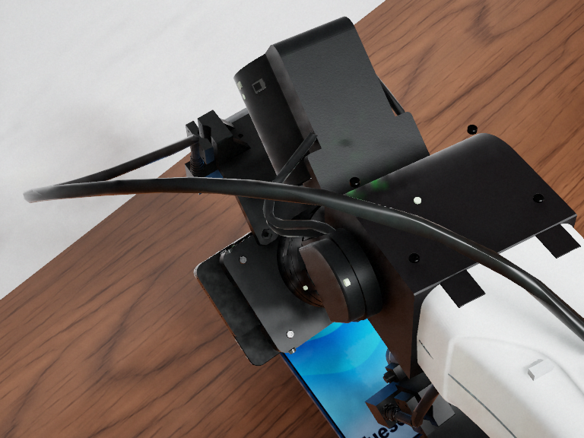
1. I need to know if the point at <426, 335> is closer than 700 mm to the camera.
Yep.
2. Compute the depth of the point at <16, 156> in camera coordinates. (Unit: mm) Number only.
589
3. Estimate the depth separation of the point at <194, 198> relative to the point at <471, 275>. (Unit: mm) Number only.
423
